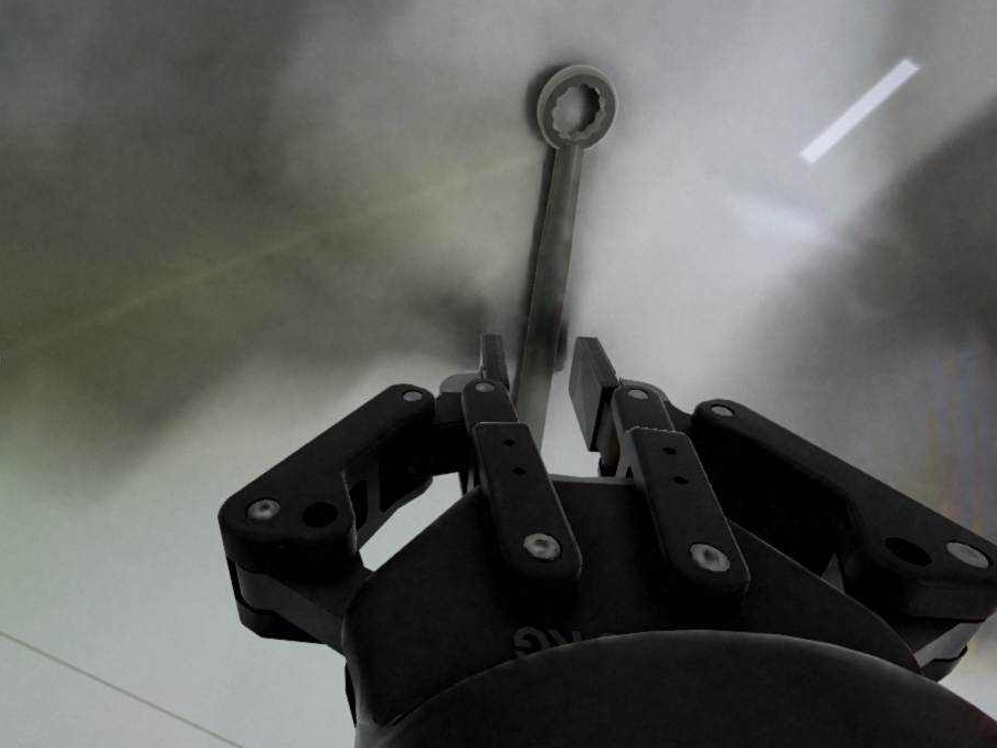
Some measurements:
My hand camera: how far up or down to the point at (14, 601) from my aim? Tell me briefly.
Around 14.9 centimetres down, I think.

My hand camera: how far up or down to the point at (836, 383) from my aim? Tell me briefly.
Around 1.1 centimetres down, I think.

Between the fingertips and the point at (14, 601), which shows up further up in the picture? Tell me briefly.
The fingertips are further up in the picture.

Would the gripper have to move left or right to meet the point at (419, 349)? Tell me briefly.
Easy: left.

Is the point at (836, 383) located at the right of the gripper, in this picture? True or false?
True.

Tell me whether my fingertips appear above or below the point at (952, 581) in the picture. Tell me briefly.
In the picture, the fingertips are above the point at (952, 581).

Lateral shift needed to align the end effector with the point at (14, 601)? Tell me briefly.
Estimate: 25.2 centimetres to the left.

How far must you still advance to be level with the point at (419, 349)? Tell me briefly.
Approximately 1.0 centimetres.

